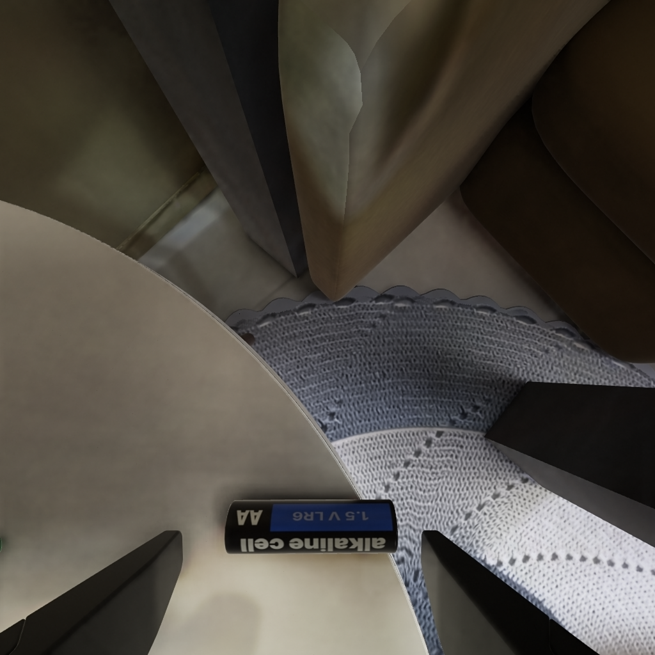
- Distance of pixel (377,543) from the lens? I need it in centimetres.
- 9.7 centimetres
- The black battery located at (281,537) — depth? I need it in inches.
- 3.8 inches
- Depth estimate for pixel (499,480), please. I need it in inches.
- 26.1 inches
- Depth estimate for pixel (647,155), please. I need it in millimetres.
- 383 millimetres
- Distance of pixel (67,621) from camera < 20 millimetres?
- no
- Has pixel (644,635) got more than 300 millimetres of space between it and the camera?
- yes
